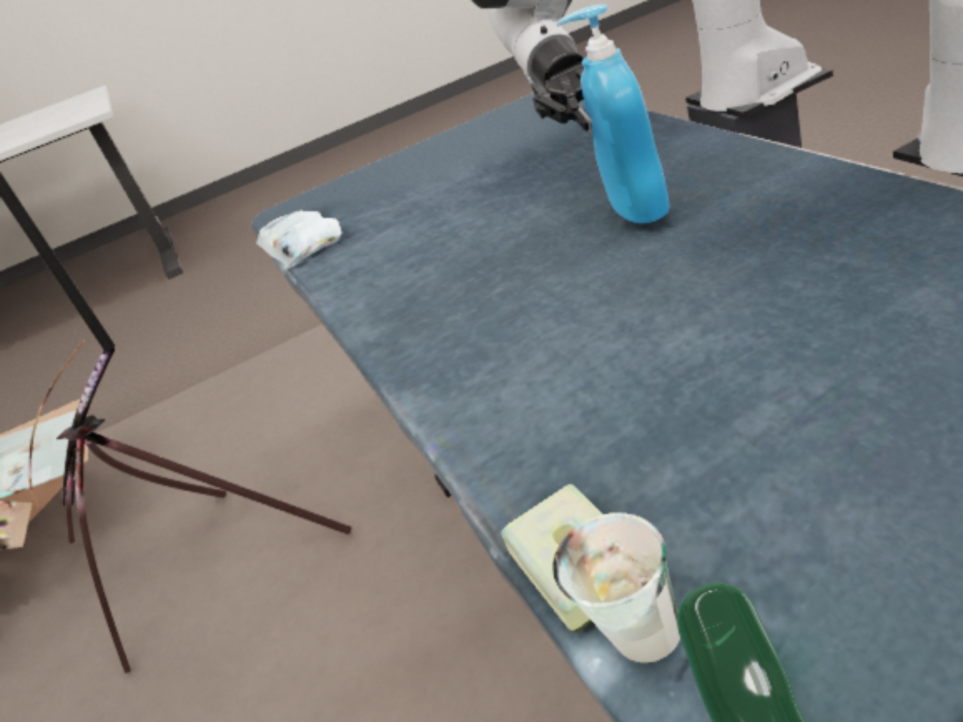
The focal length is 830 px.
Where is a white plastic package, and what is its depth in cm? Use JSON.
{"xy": [298, 235], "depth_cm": 145.8}
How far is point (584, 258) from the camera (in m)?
1.173
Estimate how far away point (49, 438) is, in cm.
213.0
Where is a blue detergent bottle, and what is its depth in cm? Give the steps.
Location: (614, 110)
Opposite edges: (585, 8), (646, 222)
Span in pixels = sqrt((646 - 585)^2 + (222 - 8)^2) = 223 px
True span ≈ 29.6 cm
Depth = focal length * true span / span in pixels = 830 * 29.6 / 223 = 110.2 cm
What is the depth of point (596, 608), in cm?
57.2
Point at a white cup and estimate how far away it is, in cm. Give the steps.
Location: (627, 569)
Opposite edges: (592, 620), (665, 547)
Span in pixels = sqrt((665 - 592)^2 + (620 - 547)^2) = 103 px
True span ≈ 7.4 cm
Depth = focal length * true span / span in pixels = 830 * 7.4 / 103 = 59.6 cm
